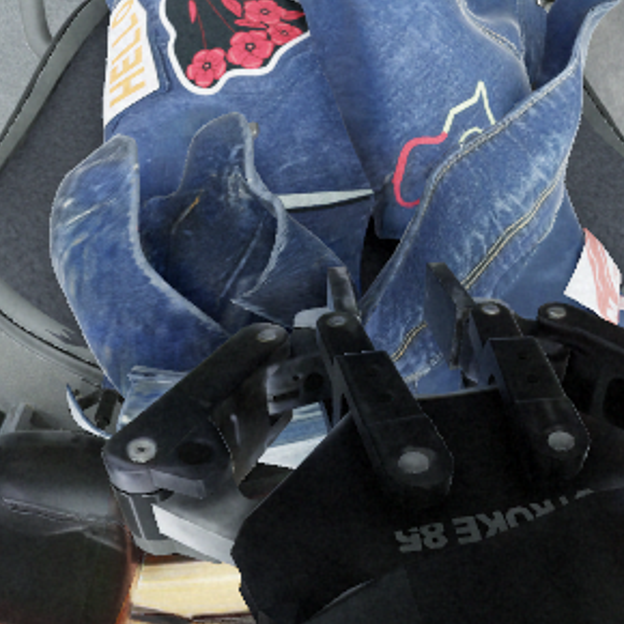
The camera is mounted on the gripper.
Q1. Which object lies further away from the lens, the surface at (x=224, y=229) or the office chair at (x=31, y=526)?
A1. The office chair at (x=31, y=526).

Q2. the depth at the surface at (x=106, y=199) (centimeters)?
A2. 15.8 cm.

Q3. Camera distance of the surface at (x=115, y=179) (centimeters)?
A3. 15.8 cm.

